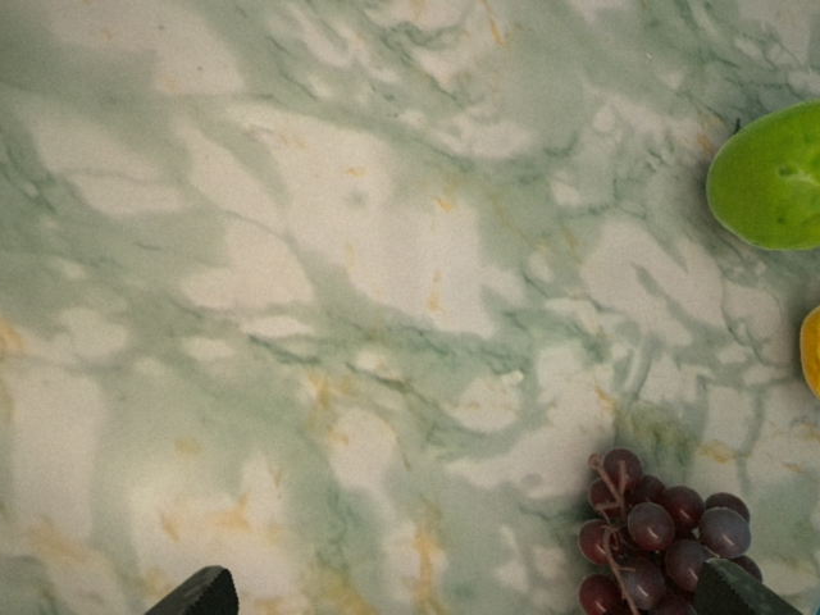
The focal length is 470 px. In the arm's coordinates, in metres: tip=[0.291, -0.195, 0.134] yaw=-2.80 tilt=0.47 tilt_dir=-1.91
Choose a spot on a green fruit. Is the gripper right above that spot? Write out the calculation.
Green fruit: pixel (798, 187)
Going straight down, the gripper lands at: (382, 432)
Error right in the picture ≈ 0.159 m
Error up in the picture ≈ 0.096 m
Picture right, in the arm's axes = (cos(yaw), sin(yaw)) = (cos(-2.80), sin(-2.80)) = (-0.942, -0.335)
Picture up, in the arm's axes = (-sin(yaw), cos(yaw)) = (0.335, -0.942)
Move = error right × picture right + error up × picture up = 0.159 × (-0.942, -0.335) + 0.096 × (0.335, -0.942) = (-0.118, -0.144) m
Goal = tip + move = (0.291, -0.195) + (-0.118, -0.144) = (0.173, -0.339) m
Length of the move = √((-0.118)² + (-0.144)²) = 0.186 m
Lined up (within 0.02 m)? 0.186 ≥ 0.02, so no
